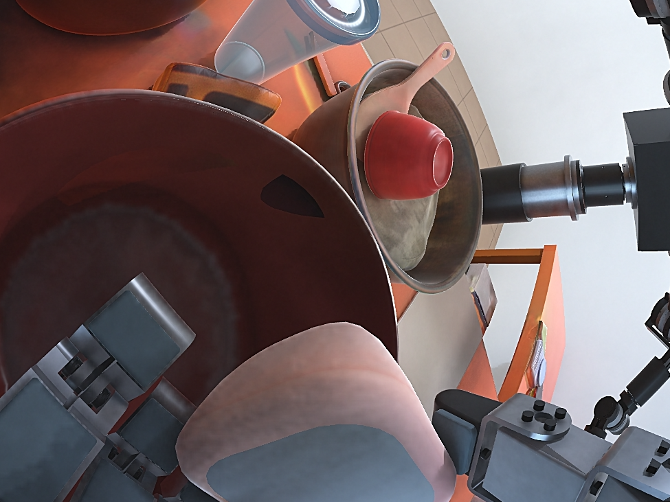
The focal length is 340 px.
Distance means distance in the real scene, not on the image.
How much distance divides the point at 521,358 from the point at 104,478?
4.526 ft

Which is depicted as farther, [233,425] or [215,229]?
[215,229]

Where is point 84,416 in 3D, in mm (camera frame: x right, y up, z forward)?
(-64, -43, 64)

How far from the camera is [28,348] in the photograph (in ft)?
0.53

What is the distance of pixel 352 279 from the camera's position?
0.18m

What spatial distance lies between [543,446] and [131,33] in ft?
1.29

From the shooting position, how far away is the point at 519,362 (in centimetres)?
113.2

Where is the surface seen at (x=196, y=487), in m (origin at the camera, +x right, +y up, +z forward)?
(-0.048, -0.084, 0.093)

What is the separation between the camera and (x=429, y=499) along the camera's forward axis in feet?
0.29

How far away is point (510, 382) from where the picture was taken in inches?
42.92

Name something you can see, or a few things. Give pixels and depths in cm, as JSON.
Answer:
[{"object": "red cup", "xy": [392, 163], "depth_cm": 28.2}, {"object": "white kitchen scale", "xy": [532, 377], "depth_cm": 110.5}]

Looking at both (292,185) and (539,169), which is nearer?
(292,185)

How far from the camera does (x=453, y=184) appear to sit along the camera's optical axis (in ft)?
1.39

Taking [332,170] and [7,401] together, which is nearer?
[7,401]

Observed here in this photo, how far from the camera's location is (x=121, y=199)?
0.21 meters

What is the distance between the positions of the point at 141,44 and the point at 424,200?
13.45 inches

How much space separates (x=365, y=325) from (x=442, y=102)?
0.31m

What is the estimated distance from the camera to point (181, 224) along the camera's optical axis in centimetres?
24.3
